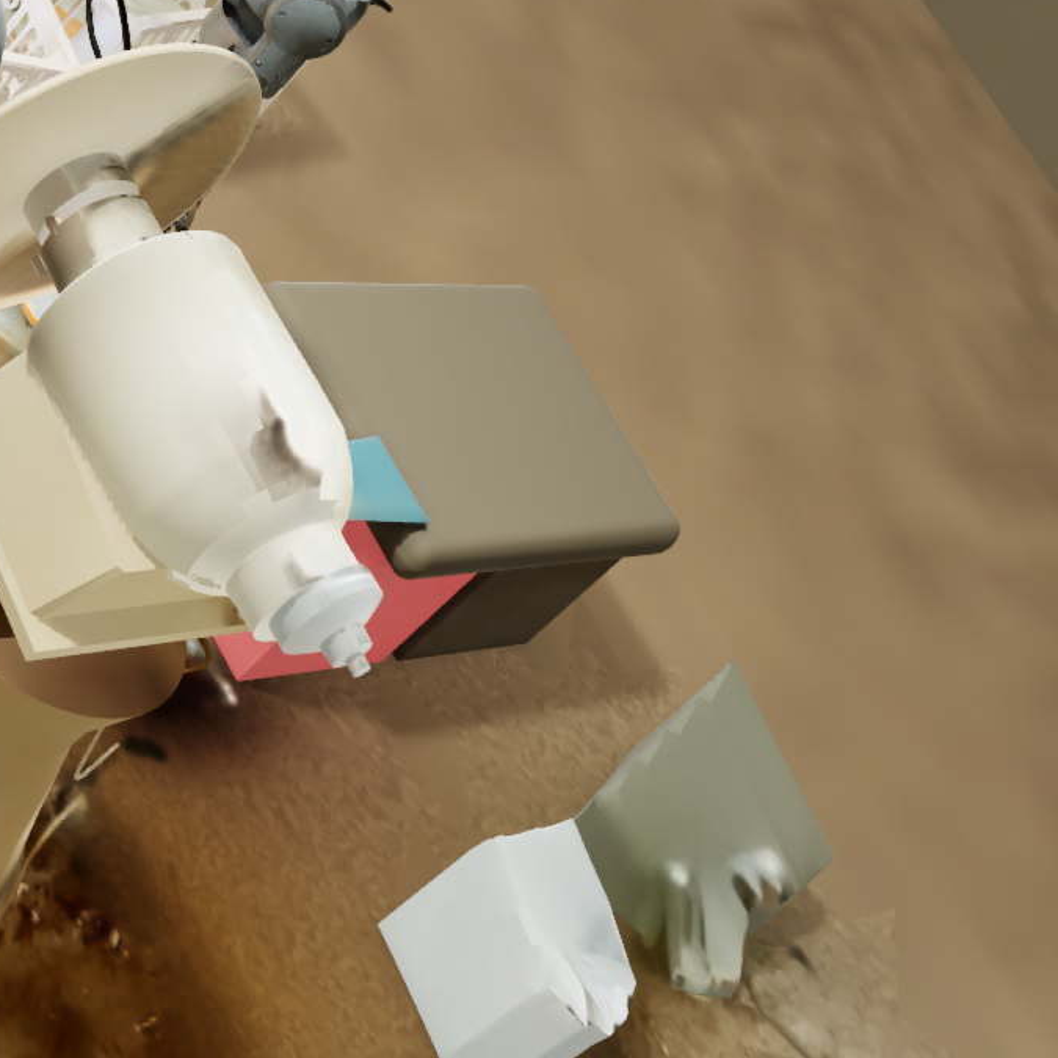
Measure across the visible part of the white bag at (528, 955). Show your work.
Physical size ≈ 18.2 cm
Opposite edges: (416, 1007), (612, 917)
Apparent size = √((612 − 416)² + (1007 − 917)²) = 216 px
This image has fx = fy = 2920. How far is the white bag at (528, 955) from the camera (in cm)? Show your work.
Depth = focal length × physical size / apparent size = 2920 × 18.2 / 216 = 246.0 cm
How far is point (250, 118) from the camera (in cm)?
193.3
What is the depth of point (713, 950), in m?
2.590
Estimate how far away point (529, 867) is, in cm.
232.7
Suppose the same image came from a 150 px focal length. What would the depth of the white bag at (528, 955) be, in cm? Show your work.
Depth = focal length × physical size / apparent size = 150 × 18.2 / 216 = 12.6 cm
